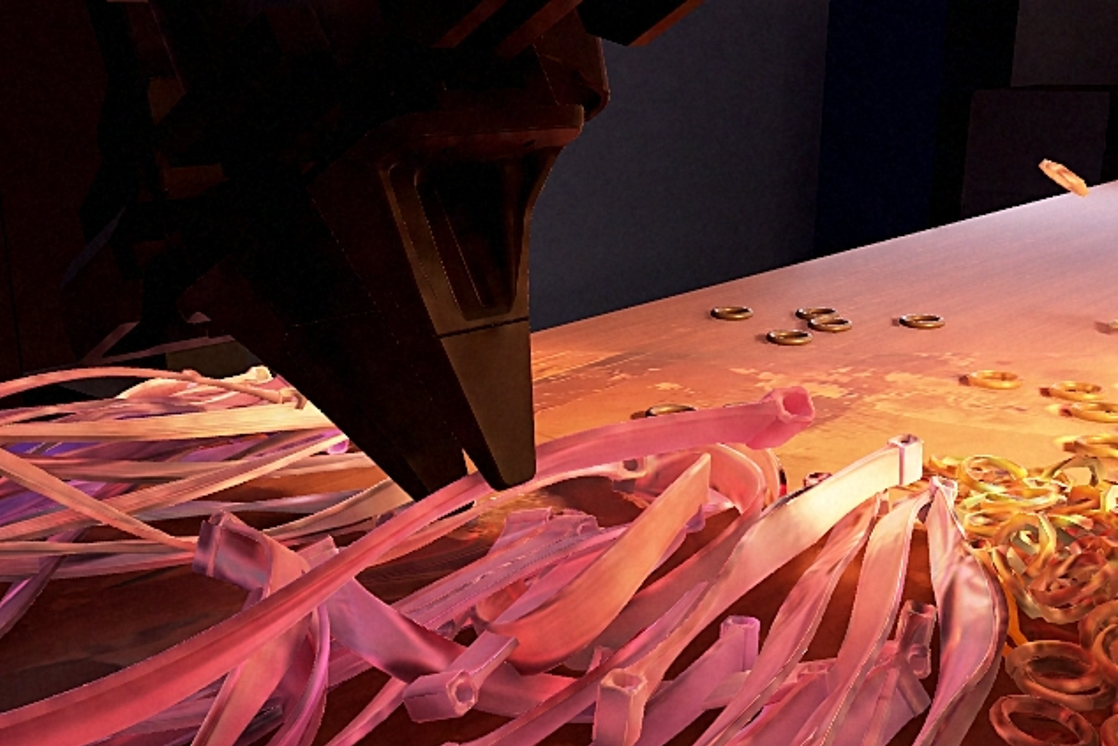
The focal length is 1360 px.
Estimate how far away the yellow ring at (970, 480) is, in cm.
54.0
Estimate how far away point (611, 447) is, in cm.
32.0
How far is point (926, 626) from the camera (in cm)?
42.3
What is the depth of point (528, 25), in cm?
25.7
